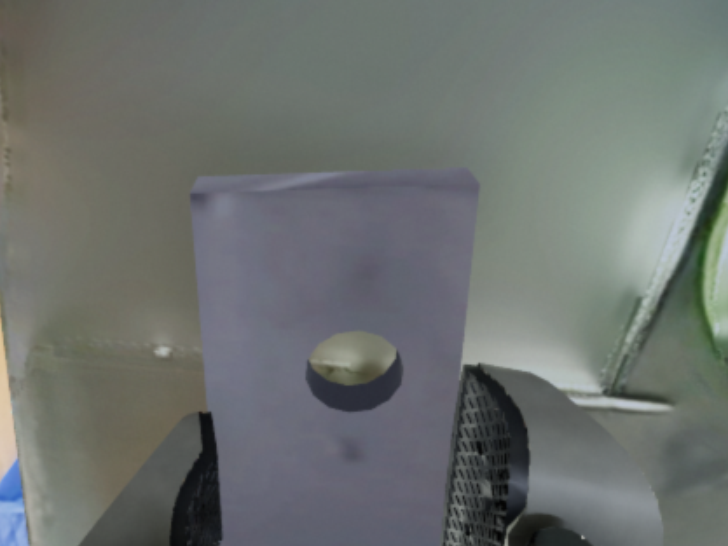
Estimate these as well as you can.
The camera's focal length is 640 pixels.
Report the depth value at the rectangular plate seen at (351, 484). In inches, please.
about 5.3 inches
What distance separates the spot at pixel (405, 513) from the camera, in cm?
about 14.1 centimetres
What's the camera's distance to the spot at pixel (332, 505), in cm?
about 13.8 centimetres
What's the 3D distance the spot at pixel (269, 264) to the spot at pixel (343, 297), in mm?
about 15 millimetres
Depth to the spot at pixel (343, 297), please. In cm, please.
about 11.6 centimetres
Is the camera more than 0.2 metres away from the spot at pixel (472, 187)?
no
